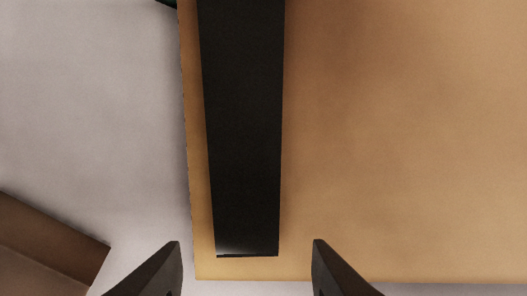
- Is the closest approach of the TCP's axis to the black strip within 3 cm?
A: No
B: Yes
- A
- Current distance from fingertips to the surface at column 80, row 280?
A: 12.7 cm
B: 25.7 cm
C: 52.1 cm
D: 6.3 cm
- D
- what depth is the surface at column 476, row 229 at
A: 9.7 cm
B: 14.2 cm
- B
